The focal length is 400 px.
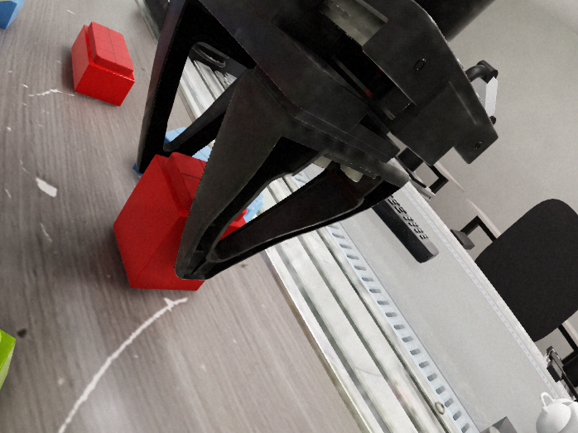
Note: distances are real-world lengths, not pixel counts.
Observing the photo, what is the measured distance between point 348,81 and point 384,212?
0.337 m

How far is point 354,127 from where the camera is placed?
0.084 m

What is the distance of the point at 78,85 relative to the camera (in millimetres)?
202

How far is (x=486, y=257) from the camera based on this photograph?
1525 millimetres

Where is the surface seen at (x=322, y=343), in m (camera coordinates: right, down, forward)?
(0.016, 0.062, 0.191)

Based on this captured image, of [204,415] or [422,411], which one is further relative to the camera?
[422,411]

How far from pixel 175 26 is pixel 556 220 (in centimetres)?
172.0

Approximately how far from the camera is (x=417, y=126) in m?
0.080

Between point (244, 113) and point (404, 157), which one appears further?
point (404, 157)

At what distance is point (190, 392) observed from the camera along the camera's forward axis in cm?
12.3

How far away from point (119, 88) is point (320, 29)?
174mm

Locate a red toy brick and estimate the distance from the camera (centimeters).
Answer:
(102, 52), 20.5 centimeters

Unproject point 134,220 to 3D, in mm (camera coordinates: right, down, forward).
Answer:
(-58, 1, 143)

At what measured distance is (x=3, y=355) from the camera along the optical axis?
0.071 m

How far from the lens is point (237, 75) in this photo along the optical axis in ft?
1.455

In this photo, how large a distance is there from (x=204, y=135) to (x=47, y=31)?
0.190 metres

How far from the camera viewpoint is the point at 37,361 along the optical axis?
0.094m

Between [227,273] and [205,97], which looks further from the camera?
[205,97]

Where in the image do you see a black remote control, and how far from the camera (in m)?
(411, 242), 0.397 m
